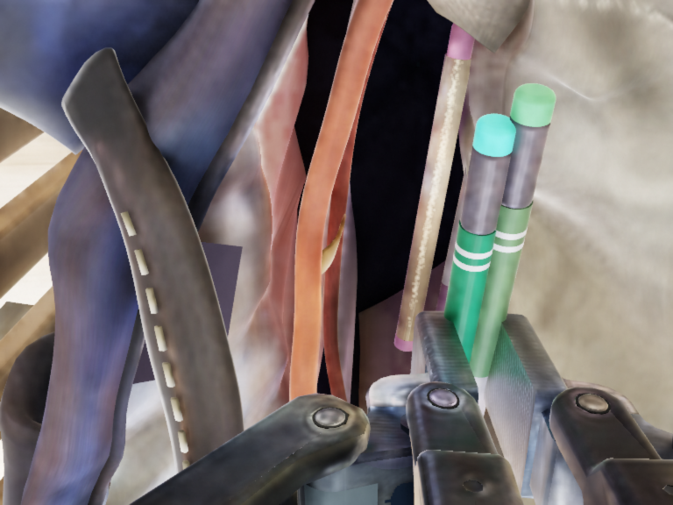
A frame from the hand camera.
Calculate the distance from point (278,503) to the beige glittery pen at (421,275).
About 22.2 centimeters.
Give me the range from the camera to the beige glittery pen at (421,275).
About 32.3 centimeters.
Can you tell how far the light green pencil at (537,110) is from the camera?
About 13.2 centimeters.
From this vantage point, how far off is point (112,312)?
About 16.6 centimeters.
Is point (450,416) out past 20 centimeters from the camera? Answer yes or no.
No.
